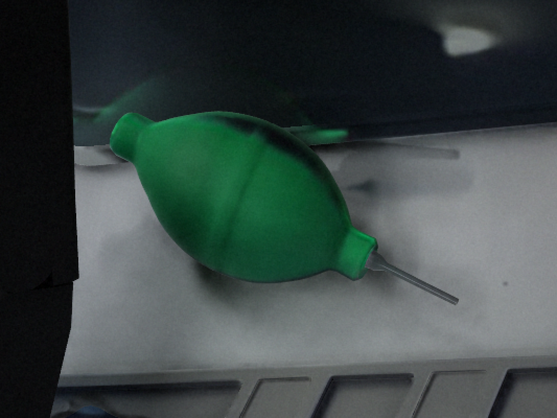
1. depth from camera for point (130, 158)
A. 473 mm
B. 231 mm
A.
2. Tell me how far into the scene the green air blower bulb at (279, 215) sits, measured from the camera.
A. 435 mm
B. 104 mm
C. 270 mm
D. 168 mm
A.
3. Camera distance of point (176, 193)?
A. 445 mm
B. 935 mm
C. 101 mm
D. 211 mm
A.
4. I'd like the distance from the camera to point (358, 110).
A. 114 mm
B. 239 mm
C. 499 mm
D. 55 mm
C.
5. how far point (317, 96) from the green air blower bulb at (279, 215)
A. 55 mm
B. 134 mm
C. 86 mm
C.
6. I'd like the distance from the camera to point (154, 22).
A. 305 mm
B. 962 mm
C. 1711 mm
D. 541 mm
D.
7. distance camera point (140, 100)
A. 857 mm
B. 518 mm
B.
